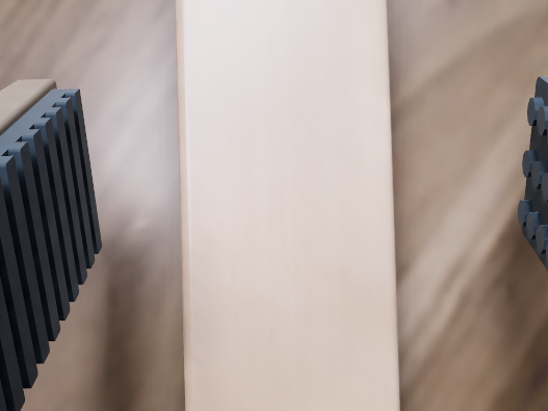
[request] From the camera, how far is the surface at (253, 40)? Round it.
[reply] 11 cm
[request] Measure how far the surface at (118, 118) is from the gripper's fingertips. Round it.
[reply] 4 cm
[request] In this camera frame, is the surface at (253, 40) above or below where the gripper is pointing, i.e. should it move up or down?
[reply] Up
[request] Tell me whether the surface at (177, 148) sits left of the fingers. Return a boolean.
[reply] True
[request] With 4.5 cm more along my pointing direction, would I still be short of the surface at (177, 148)? Return a boolean.
[reply] False
